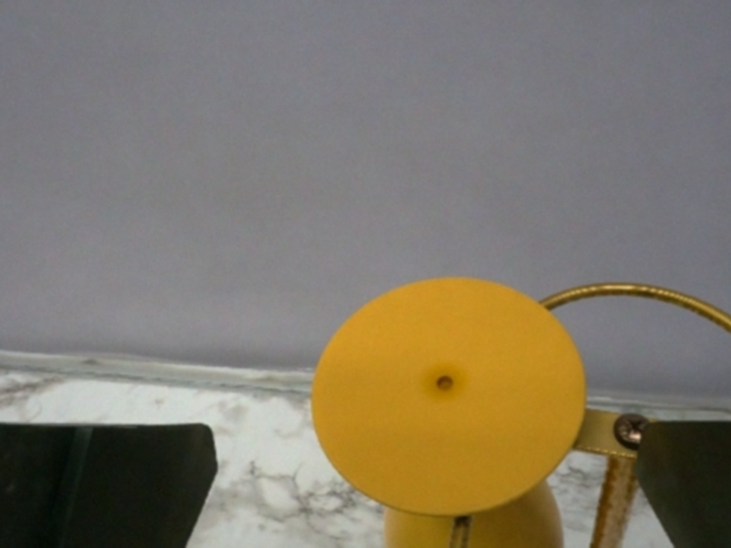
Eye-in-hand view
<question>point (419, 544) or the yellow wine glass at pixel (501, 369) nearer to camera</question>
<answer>yellow wine glass at pixel (501, 369)</answer>
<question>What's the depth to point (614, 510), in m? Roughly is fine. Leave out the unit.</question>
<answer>0.15</answer>
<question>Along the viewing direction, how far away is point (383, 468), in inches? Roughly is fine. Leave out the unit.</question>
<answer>5</answer>
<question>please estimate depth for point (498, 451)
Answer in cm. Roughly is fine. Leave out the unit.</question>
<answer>12</answer>
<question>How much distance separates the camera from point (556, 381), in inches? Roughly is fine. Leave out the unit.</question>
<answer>5</answer>
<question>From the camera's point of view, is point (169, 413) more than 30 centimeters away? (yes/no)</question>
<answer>yes</answer>
